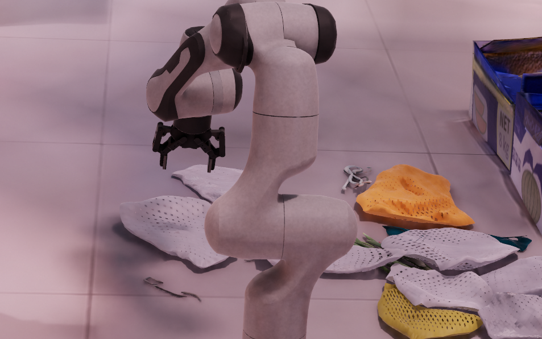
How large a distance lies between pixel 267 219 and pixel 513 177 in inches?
52.13

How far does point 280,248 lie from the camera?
9.056 ft

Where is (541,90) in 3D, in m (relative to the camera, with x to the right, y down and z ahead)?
(0.638, -0.186, 3.925)

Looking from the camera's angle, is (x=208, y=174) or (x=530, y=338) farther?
(x=208, y=174)

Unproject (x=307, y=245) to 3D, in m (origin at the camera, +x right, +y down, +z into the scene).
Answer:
(0.061, 0.126, 2.759)

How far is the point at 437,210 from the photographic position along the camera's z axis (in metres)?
3.707

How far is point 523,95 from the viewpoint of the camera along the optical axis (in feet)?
12.666

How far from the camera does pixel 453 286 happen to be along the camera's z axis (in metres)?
3.347

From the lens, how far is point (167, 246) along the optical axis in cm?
344.2

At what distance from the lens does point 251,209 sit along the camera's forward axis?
274.0 centimetres

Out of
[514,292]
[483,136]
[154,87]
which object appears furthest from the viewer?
[483,136]

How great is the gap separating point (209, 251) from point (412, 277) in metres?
0.421

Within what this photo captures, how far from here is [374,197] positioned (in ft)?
12.151

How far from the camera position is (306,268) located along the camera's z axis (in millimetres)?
2776

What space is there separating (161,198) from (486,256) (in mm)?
709

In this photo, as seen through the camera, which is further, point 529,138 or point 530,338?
point 529,138

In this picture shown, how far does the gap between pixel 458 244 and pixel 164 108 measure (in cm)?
76.7
